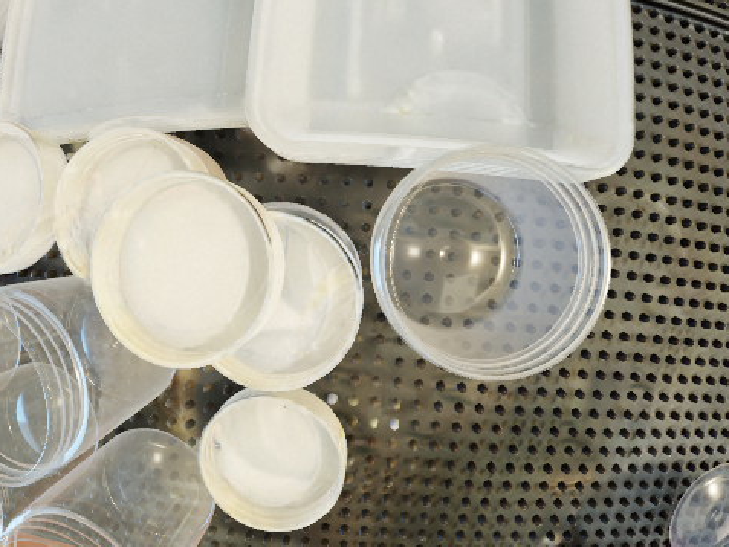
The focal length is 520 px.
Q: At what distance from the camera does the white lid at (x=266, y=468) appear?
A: 21.6 cm.
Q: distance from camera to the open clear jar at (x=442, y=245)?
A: 20.7 cm.
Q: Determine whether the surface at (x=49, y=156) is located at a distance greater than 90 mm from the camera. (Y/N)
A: Y.
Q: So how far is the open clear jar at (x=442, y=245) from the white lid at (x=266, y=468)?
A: 12.2 cm.
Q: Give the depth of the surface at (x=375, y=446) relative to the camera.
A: 22.3 cm.
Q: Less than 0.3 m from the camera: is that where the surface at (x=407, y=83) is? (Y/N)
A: Y.
